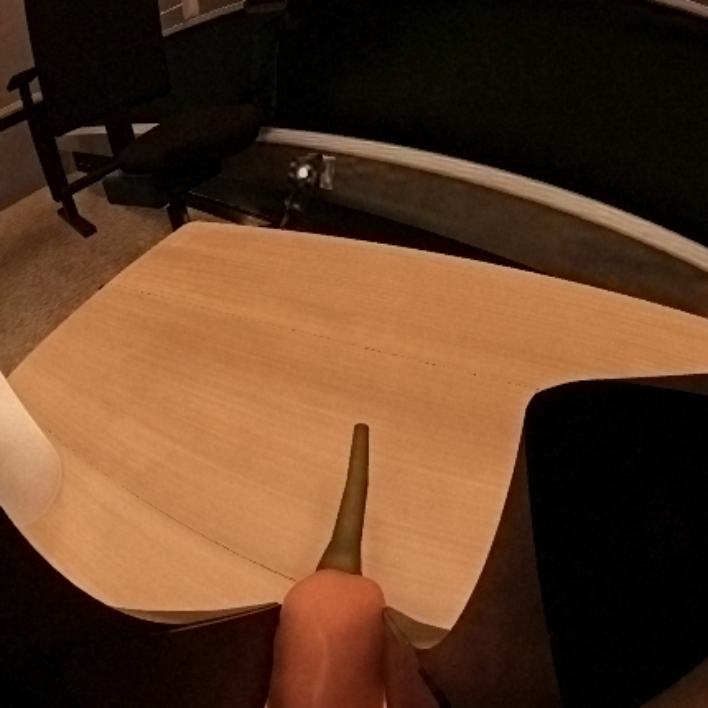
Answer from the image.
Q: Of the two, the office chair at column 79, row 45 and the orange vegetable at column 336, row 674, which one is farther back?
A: office chair
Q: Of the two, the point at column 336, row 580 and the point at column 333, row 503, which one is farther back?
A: point at column 333, row 503
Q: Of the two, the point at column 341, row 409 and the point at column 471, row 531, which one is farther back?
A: point at column 341, row 409
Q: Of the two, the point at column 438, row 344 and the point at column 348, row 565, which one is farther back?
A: point at column 438, row 344
